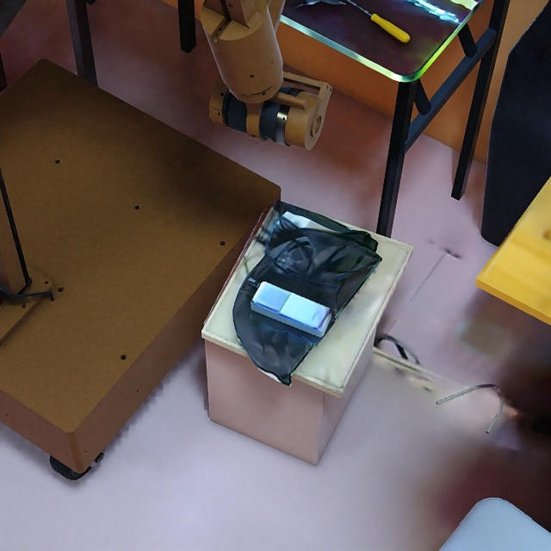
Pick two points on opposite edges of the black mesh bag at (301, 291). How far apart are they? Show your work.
Physical span ~ 16.8 cm
Edges: (260, 261), (336, 317)
Apparent span = sqrt((336 - 260)**2 + (317 - 261)**2) = 94 px
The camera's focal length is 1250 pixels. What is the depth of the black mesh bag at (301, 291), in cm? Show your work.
Distance = focal length * physical span / apparent span = 1250 * 16.8 / 94 = 223.4 cm
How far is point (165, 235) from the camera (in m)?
2.243
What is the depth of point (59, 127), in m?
2.379
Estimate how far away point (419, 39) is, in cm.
193.8
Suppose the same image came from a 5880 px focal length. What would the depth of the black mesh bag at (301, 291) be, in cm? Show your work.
Distance = focal length * physical span / apparent span = 5880 * 16.8 / 94 = 1050.9 cm
